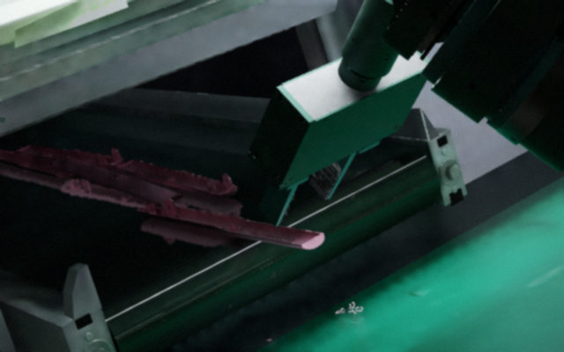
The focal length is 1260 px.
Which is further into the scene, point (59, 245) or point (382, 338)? Point (59, 245).
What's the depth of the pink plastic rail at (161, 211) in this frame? About 1.4m.
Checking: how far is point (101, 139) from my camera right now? About 1.8m.
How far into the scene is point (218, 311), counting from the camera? About 1.2m.
